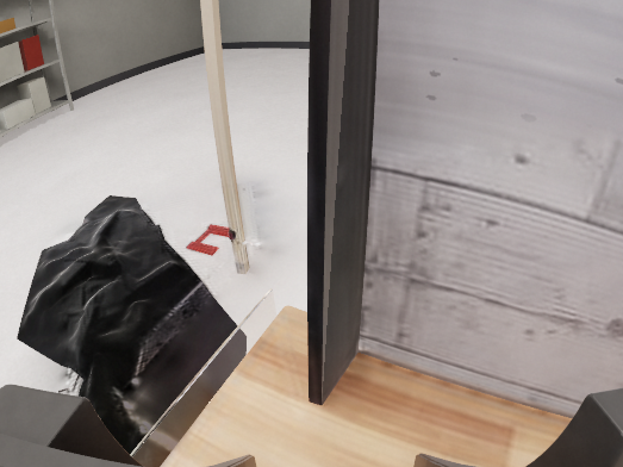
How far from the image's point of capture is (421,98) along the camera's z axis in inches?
5.25

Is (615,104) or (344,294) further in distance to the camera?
(344,294)

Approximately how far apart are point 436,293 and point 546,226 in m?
0.06

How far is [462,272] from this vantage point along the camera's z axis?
16.3 cm

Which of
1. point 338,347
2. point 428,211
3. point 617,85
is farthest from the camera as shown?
point 338,347

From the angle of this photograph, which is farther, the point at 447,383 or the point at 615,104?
the point at 447,383

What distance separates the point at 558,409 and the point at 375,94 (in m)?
0.19

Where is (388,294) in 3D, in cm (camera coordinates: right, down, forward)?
(3.8, 3.0, 19.0)

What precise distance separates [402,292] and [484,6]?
131 mm

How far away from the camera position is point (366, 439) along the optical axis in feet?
0.59

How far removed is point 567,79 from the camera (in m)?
0.10

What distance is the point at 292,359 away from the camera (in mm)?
224

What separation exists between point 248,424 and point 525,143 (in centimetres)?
18.3

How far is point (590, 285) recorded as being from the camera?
13.3 centimetres

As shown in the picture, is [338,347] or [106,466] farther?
[338,347]

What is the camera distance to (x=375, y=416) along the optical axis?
18.9 centimetres

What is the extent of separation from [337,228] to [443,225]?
0.147ft

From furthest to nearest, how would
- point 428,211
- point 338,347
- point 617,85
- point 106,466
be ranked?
point 338,347 → point 428,211 → point 617,85 → point 106,466

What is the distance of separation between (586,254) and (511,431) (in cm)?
10.7

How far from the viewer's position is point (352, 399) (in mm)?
199

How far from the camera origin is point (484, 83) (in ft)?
0.39

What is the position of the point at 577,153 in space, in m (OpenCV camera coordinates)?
(0.090, -0.030, 0.113)

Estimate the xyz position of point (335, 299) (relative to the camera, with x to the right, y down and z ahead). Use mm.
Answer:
(10, 28, 167)
